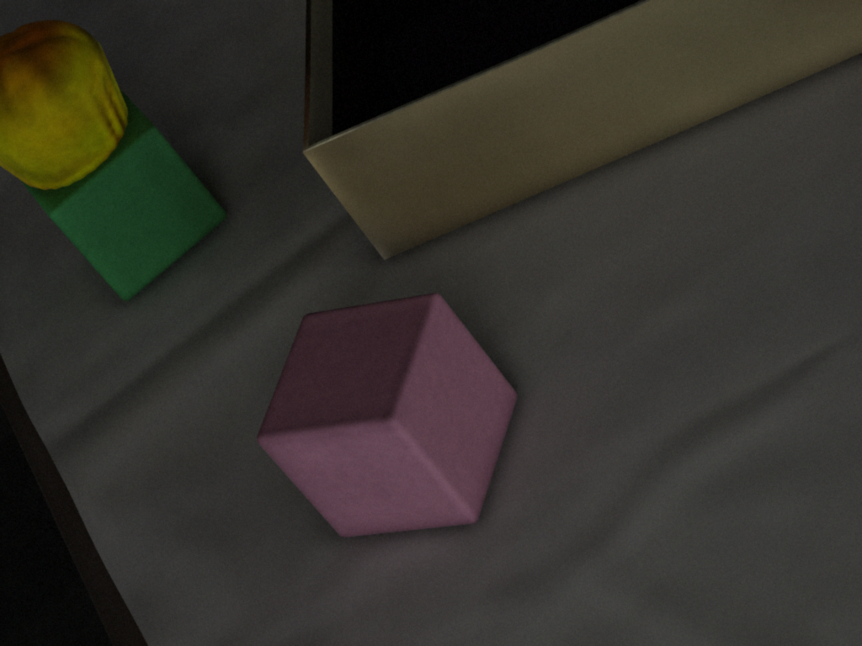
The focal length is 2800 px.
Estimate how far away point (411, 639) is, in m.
1.00
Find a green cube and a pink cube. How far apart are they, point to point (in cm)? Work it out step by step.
Green cube: at (120, 240), depth: about 121.9 cm
Pink cube: at (364, 431), depth: about 99.6 cm
Gap across the image: about 13.4 cm
Depth gap = 121.9 - 99.6 = 22.3 cm
Distance = sqrt(gap across the image^2 + depth gap^2) = sqrt(13.4^2 + 22.3^2) = 26.0 cm
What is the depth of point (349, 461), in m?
1.01
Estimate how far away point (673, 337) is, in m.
1.04
